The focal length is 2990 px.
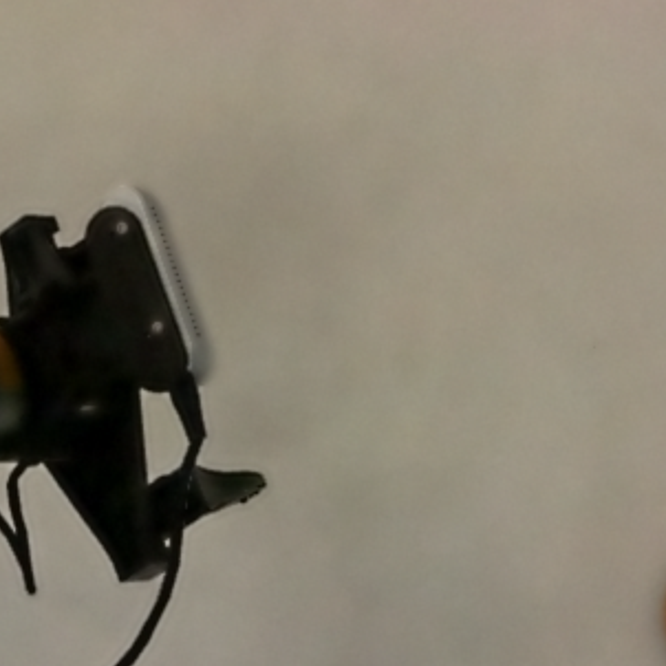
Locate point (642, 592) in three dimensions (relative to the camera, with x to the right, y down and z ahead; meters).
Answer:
(0.152, 0.128, 1.473)

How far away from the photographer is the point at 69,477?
4.148 ft

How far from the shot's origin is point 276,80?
5.081ft

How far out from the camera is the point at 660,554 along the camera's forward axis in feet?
4.848

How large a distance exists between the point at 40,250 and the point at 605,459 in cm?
35.2

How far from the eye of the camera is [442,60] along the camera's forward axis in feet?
5.088

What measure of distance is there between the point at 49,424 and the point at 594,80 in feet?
1.476

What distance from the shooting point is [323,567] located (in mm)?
1478

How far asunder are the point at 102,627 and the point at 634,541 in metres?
0.266

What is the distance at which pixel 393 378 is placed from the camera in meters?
1.504

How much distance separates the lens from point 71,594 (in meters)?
1.475

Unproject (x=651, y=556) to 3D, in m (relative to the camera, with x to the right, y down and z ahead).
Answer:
(0.157, 0.110, 1.478)

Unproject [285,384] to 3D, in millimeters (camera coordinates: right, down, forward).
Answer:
(-24, 26, 1504)

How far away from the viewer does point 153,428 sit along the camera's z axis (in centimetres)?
149.8

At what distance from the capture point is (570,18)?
155.6cm
